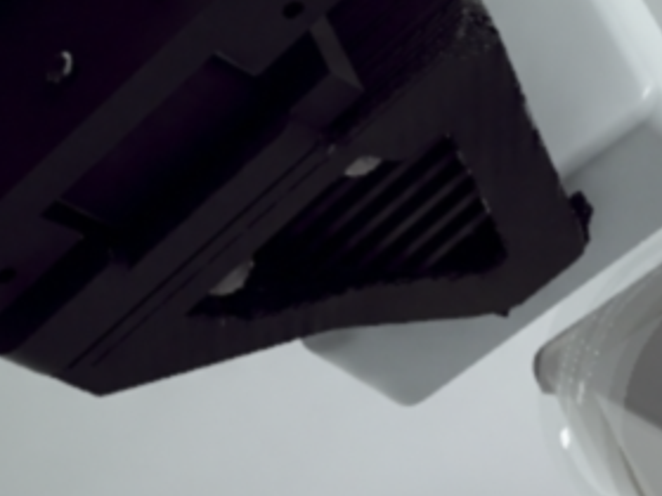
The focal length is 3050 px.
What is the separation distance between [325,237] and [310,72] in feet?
0.150

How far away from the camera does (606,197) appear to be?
40.1cm

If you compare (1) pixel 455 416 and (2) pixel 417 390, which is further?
(1) pixel 455 416

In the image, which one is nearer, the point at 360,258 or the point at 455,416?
the point at 360,258

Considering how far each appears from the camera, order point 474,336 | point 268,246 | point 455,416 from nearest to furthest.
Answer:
1. point 268,246
2. point 474,336
3. point 455,416

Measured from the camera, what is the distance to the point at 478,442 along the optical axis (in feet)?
2.434

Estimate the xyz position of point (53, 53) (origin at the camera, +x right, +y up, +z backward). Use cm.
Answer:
(-3.0, 2.1, -32.9)

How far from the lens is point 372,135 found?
0.337 meters

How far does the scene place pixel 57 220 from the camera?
1.094 ft

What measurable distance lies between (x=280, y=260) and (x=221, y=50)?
58mm

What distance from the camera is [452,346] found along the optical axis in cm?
41.4

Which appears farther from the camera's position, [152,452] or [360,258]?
[152,452]

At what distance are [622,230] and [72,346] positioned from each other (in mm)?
93

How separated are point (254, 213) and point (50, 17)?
32mm

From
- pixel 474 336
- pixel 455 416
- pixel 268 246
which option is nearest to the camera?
pixel 268 246

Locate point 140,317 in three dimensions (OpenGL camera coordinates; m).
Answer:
(-0.022, -0.008, -0.347)

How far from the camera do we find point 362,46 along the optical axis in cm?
34.0

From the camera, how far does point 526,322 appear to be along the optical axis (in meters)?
0.416

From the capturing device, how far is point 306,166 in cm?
33.7

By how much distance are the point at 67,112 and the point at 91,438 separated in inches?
17.48

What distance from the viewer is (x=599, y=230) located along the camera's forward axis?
0.406 metres

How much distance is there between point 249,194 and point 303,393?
0.424 meters

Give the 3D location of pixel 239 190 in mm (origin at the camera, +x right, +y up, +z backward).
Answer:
(-10, 6, -337)
